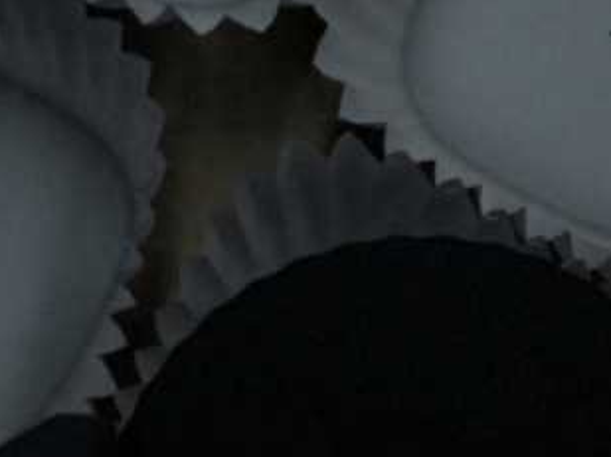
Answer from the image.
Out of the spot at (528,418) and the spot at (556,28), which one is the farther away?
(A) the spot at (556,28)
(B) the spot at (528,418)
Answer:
(A)
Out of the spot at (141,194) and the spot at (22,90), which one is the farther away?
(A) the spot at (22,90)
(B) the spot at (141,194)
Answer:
(A)
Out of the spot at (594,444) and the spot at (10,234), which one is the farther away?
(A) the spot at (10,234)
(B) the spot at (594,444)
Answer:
(A)
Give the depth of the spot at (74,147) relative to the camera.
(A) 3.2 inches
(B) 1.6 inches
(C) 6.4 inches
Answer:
(C)
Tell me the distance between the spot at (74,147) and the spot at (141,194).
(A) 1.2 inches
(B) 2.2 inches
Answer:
(A)
